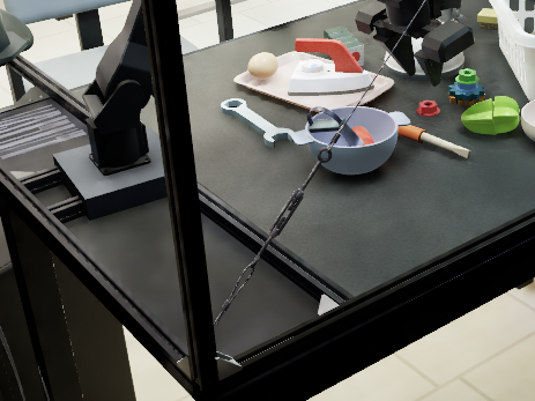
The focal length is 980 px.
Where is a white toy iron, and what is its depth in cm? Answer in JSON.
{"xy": [339, 79], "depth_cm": 147.0}
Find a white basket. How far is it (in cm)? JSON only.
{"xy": [529, 75], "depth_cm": 139.3}
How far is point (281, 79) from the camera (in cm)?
154.0
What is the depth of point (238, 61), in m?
1.621
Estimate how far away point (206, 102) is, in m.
1.493
